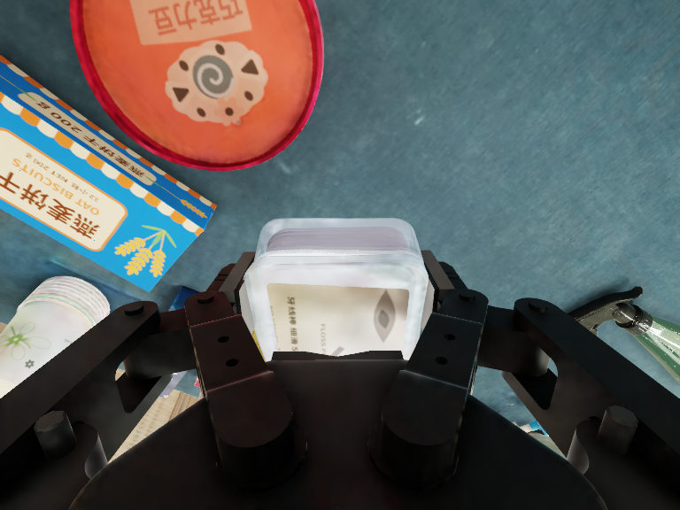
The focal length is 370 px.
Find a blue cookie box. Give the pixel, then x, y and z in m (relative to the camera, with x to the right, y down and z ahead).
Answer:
[45, 178], at (-0.226, -0.059, 0.287)

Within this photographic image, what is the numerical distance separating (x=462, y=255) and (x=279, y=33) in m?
0.29

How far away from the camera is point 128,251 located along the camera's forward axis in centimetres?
32.7

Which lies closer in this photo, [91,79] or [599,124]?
[91,79]

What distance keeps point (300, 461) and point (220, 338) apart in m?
0.03

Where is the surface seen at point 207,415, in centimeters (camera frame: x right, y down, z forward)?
(-2.5, 3.0, 7.1)

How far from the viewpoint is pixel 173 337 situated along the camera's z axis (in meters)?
0.10

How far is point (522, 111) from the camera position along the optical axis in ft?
1.00

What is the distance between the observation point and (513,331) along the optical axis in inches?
4.07

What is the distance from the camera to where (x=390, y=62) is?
28.4 cm

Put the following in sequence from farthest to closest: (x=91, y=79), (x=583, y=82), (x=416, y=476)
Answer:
(x=583, y=82) > (x=91, y=79) > (x=416, y=476)

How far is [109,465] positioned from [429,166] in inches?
12.49

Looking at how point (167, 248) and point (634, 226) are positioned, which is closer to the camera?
point (167, 248)

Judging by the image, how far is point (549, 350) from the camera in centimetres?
9.2

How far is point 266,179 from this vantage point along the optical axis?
0.34 metres

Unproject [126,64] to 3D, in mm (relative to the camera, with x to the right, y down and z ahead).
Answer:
(-103, -92, 181)

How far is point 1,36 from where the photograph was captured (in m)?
0.27

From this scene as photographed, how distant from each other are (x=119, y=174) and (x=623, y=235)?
46.7 cm
